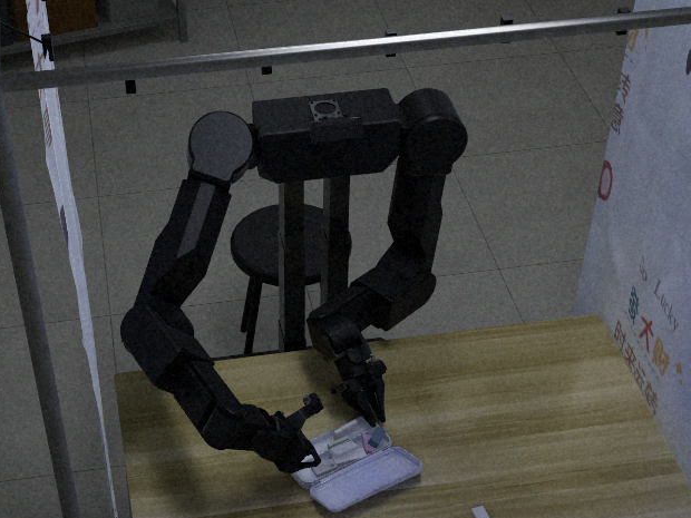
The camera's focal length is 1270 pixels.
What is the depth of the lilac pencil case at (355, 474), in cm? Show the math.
Physical size ≈ 20.4 cm
Edges: (310, 494), (408, 452)
Size in the image = √((408 − 310)² + (494 − 452)²) = 107 px
Depth = focal length × physical size ÷ size in the image = 1270 × 20.4 ÷ 107 = 242.1 cm
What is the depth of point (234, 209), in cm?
415.5
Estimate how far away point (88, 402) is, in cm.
351.9
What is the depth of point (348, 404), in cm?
242.8
